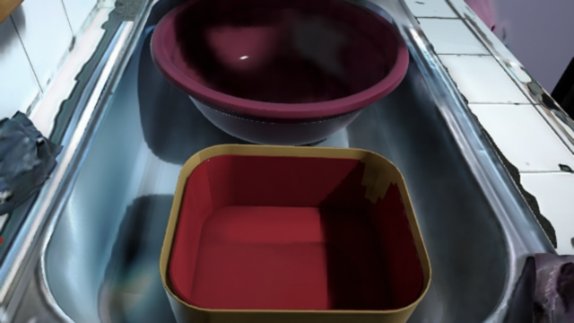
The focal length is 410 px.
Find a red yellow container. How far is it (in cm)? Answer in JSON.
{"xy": [374, 174], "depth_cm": 40.9}
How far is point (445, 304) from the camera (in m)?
0.378
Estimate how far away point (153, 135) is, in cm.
52.4
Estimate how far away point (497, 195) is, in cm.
35.7
